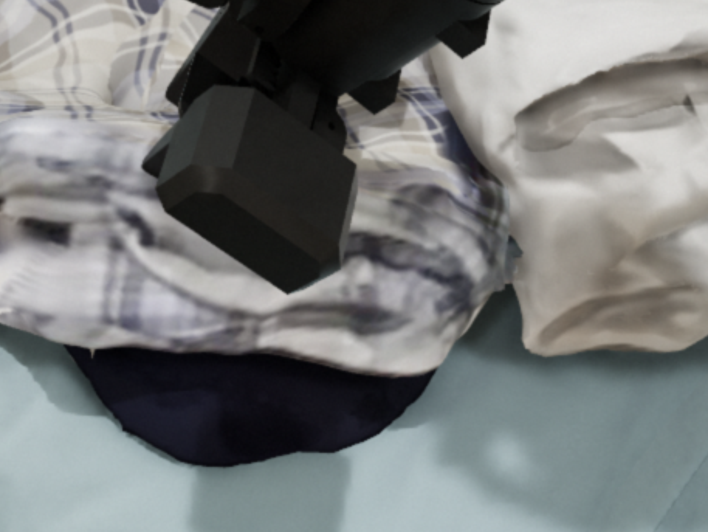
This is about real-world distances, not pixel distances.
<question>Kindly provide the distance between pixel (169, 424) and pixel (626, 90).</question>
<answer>0.230 metres</answer>
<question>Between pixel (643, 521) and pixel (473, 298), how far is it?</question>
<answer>0.123 metres</answer>
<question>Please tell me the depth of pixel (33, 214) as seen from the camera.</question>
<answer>0.566 metres</answer>
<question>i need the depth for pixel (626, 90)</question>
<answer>0.599 metres</answer>
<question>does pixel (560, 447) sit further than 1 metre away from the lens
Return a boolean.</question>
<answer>false</answer>
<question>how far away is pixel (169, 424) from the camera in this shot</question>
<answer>0.585 metres</answer>
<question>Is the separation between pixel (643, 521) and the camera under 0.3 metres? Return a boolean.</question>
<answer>false</answer>
